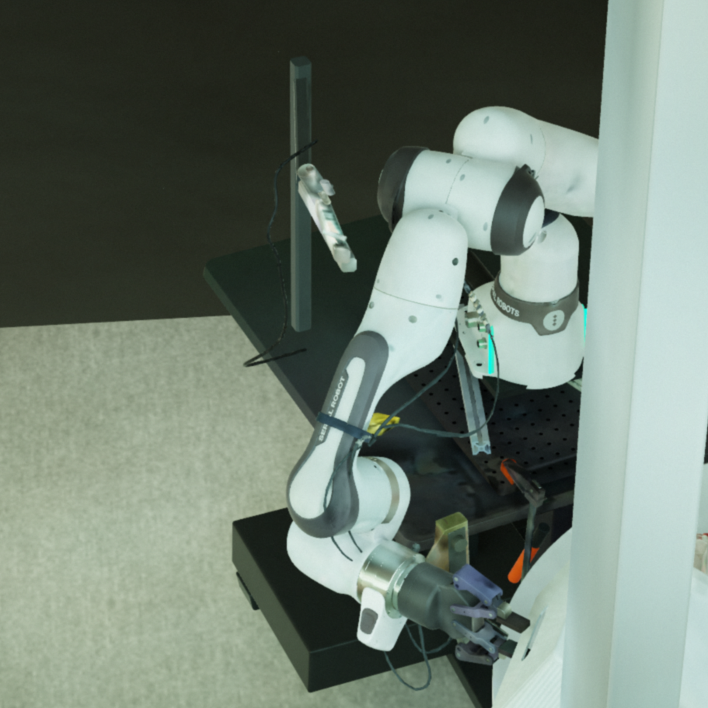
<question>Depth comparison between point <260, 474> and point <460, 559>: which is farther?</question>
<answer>The farther one is point <260, 474>.</answer>
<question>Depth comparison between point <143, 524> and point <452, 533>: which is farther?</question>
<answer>The farther one is point <143, 524>.</answer>
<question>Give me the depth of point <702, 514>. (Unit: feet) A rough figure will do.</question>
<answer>Depth: 14 feet.</answer>
